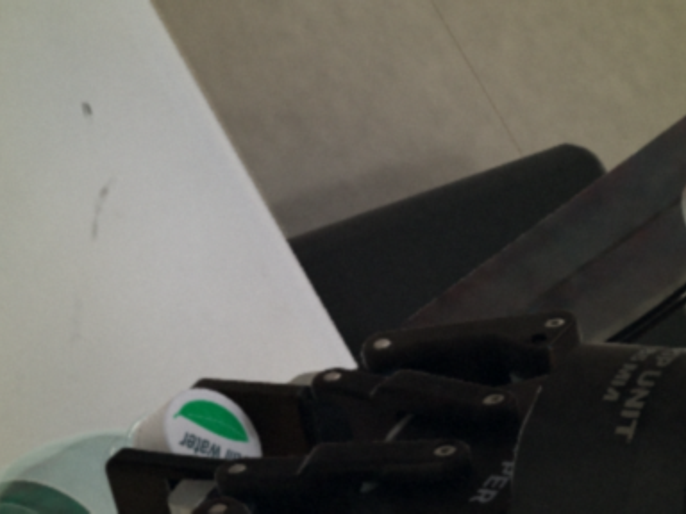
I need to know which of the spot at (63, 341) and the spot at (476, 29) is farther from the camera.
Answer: the spot at (476, 29)
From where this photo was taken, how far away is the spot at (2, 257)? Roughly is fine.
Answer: approximately 1.1 meters
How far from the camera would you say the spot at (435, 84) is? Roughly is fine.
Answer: approximately 2.2 meters
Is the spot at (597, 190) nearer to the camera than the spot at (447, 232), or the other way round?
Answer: the spot at (597, 190)
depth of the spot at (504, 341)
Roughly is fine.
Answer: approximately 0.7 meters
